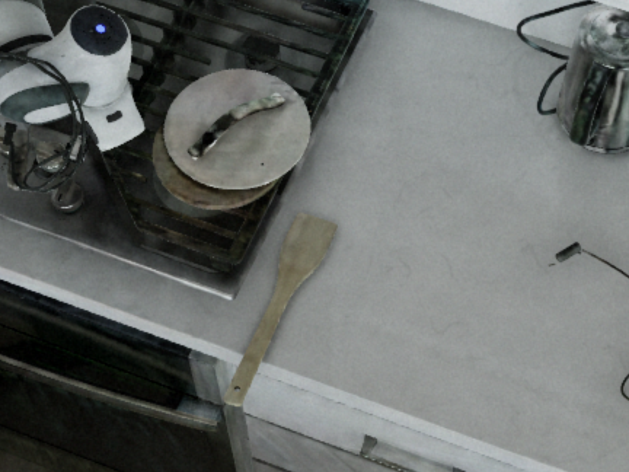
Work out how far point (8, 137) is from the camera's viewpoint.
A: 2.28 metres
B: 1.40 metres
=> A
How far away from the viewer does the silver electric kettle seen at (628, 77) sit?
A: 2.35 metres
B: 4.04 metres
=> A
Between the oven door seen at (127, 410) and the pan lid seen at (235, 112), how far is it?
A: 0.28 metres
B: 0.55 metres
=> B
